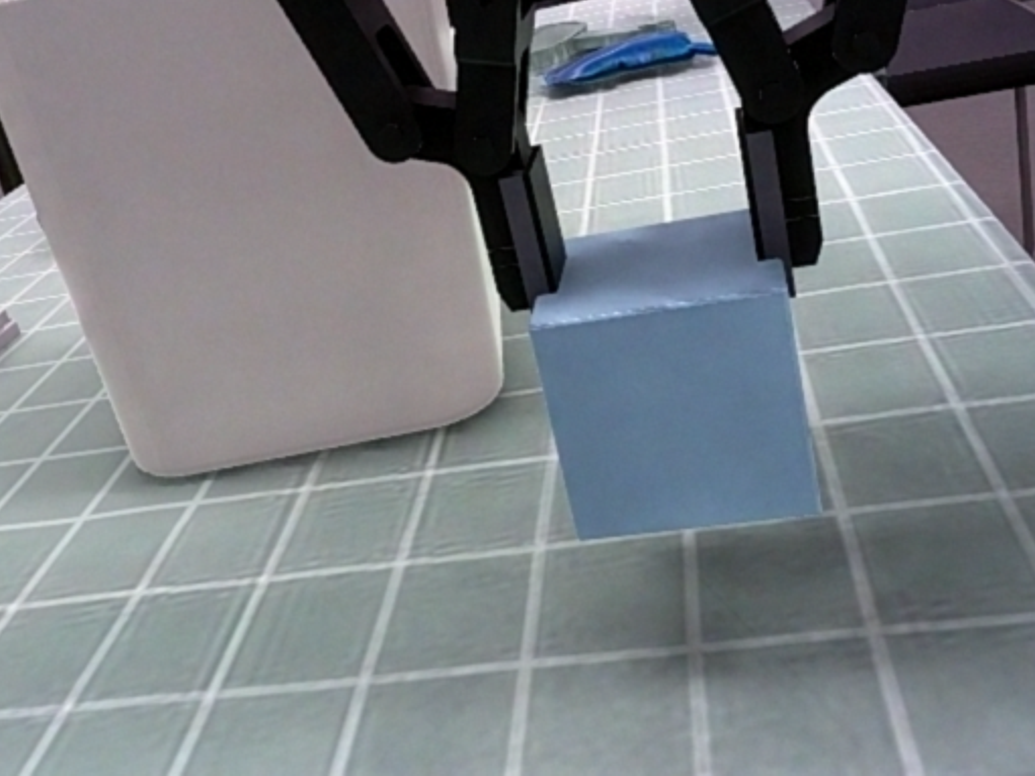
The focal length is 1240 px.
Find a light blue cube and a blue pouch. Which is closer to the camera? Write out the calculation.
Light blue cube: pixel (659, 394), depth: about 25.0 cm
Blue pouch: pixel (596, 65), depth: about 82.9 cm
Comparison: 25.0 < 82.9
Closer: light blue cube
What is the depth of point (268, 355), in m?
0.397
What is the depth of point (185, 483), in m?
0.414
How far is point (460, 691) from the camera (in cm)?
28.4
